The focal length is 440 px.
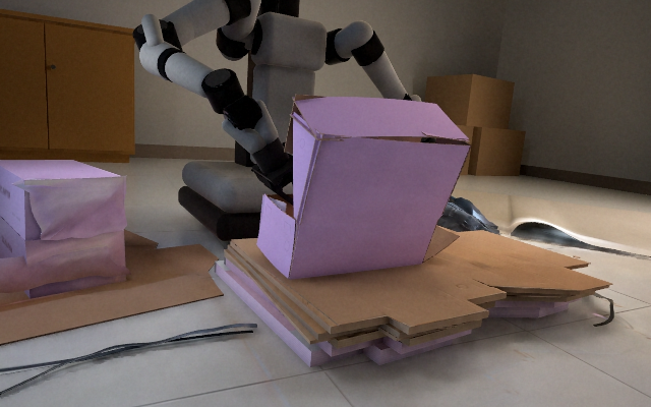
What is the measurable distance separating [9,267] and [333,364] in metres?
0.564

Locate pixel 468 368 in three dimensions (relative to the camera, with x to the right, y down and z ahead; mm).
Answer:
(211, 244, 642)

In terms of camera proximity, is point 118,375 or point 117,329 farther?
point 117,329

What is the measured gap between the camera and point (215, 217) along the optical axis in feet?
3.505

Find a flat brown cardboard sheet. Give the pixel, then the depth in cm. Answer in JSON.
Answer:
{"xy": [19, 313], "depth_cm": 69.9}

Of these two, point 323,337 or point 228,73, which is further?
point 228,73

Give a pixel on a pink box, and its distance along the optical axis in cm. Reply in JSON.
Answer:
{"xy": [24, 205], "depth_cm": 72.7}

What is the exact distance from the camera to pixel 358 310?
614mm

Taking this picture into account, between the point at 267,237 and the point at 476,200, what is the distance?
5.836ft

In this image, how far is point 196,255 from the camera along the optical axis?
105.4 centimetres

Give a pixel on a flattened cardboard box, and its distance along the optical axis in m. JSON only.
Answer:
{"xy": [338, 297], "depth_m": 0.656}

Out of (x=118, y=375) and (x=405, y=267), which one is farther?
(x=405, y=267)

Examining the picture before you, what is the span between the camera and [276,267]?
0.751 meters

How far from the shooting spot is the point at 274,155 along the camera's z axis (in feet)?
2.501

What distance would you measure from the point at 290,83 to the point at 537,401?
967 mm

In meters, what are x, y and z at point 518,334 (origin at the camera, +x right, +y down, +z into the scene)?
(0.340, 0.231, 0.769)

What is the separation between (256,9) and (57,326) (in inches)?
32.44

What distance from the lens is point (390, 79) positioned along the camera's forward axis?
4.242 ft

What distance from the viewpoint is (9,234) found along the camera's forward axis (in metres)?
0.826

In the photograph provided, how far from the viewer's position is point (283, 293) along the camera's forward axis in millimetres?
688
